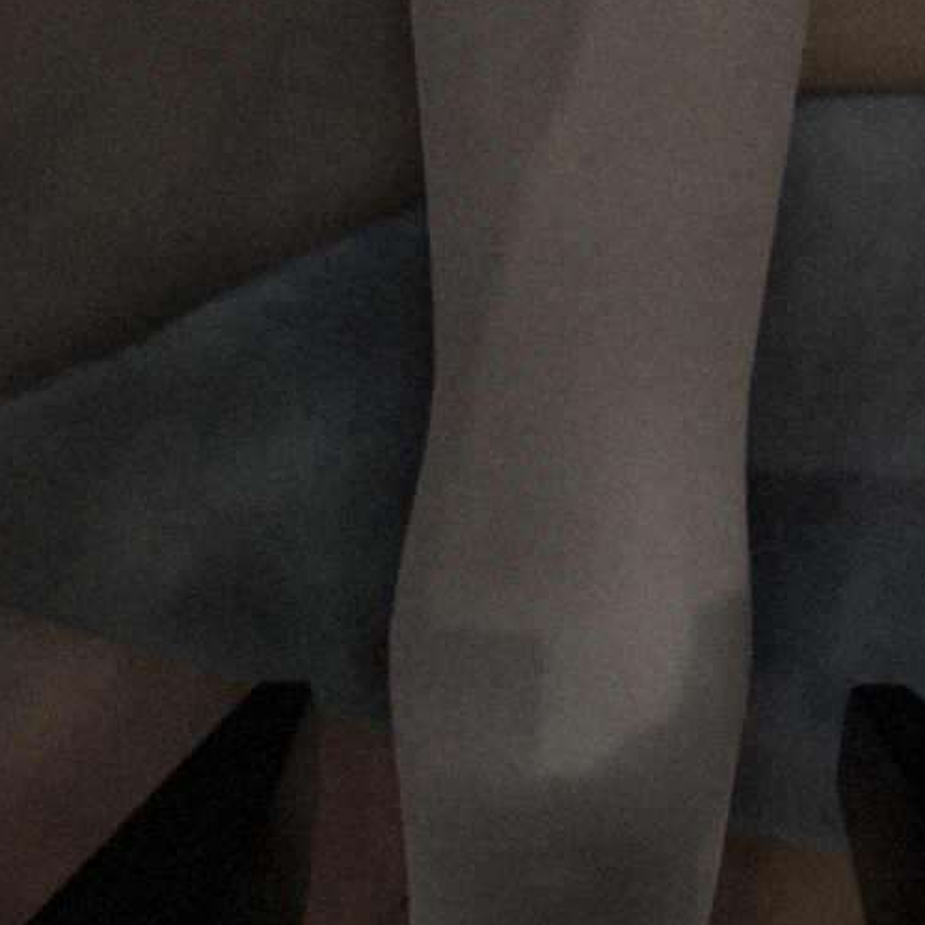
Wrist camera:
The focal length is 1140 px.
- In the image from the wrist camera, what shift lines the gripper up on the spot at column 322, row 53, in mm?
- Left: 19 mm; up: 49 mm
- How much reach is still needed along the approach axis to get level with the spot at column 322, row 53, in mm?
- Around 18 mm
